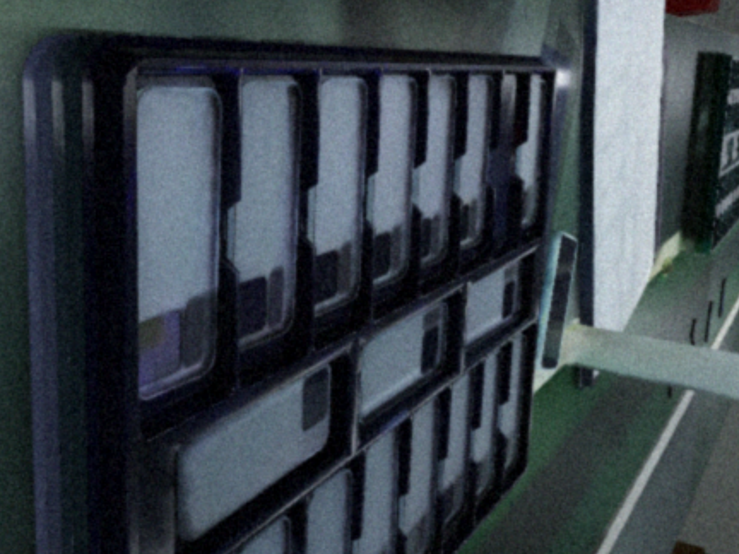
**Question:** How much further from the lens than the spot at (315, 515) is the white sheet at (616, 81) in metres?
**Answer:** 0.564

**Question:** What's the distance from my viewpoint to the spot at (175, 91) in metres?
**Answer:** 0.352

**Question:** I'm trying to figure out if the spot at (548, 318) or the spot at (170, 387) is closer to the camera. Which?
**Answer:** spot at (170, 387)

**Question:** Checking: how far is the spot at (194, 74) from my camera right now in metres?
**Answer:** 0.363

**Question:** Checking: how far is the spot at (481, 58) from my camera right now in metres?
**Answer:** 0.653

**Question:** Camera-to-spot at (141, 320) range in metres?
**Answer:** 0.358

